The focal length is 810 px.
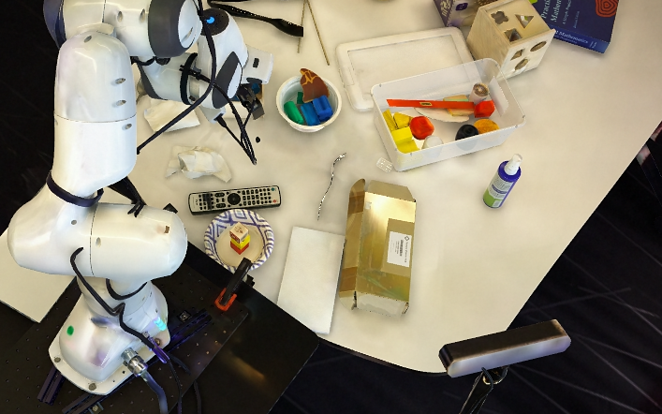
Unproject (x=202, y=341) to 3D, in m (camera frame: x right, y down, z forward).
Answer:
(-0.241, 0.253, 1.519)

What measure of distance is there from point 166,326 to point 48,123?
59.97 inches

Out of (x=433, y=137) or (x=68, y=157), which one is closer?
(x=68, y=157)

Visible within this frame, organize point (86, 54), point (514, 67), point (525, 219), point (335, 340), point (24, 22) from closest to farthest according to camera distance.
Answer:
point (86, 54)
point (335, 340)
point (525, 219)
point (514, 67)
point (24, 22)

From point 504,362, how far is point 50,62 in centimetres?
230.3

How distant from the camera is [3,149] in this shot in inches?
105.70

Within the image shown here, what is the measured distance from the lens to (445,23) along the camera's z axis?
6.951 feet

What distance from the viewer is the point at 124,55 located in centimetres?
107.9

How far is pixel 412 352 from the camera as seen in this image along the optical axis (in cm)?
171.0

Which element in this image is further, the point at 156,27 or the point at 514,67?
the point at 514,67

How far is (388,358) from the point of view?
1699mm

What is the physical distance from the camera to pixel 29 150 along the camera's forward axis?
8.832ft

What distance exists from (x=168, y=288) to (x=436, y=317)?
583 millimetres

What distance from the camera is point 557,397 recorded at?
247.0cm

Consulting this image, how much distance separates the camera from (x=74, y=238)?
1.131 meters

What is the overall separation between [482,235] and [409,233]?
0.614 feet

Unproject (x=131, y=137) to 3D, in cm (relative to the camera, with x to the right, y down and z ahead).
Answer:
(-27.6, -9.7, 111.8)
